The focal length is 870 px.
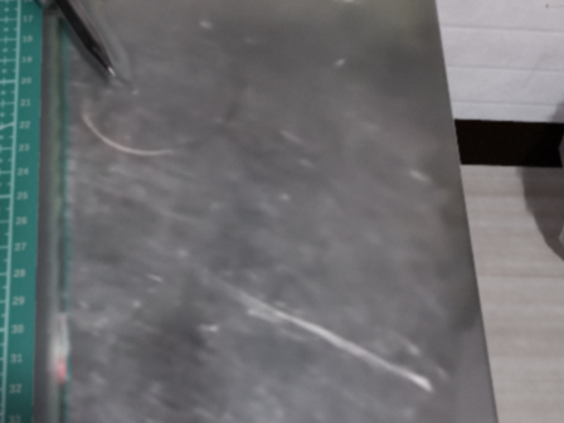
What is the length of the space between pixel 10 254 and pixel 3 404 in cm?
5.4

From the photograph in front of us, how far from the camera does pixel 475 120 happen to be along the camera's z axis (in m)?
1.219

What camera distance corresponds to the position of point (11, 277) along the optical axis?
0.305 metres

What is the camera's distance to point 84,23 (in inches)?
13.71

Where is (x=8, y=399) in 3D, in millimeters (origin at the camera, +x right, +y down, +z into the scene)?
(-90, 62, 286)

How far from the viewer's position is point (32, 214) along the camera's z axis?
317 millimetres

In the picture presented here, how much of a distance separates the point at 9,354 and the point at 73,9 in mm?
142

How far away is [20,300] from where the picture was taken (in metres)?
0.301

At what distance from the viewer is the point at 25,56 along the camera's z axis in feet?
1.146

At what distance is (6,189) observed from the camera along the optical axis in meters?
0.321

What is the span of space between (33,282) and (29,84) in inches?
3.35

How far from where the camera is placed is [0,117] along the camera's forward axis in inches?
13.22

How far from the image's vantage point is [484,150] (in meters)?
1.273

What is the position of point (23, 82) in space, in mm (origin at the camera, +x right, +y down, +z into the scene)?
(-102, -51, 343)

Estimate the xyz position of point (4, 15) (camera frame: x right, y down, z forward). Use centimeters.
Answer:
(-11.4, -8.1, 35.8)
